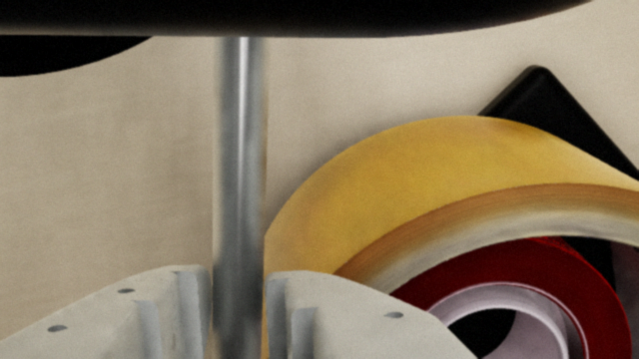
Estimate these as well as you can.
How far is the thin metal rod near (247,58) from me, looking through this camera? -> It's about 7.4 cm away.
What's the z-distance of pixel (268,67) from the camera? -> 7.6 cm, roughly.
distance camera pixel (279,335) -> That's 7.7 cm.
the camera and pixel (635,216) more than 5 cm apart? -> Yes
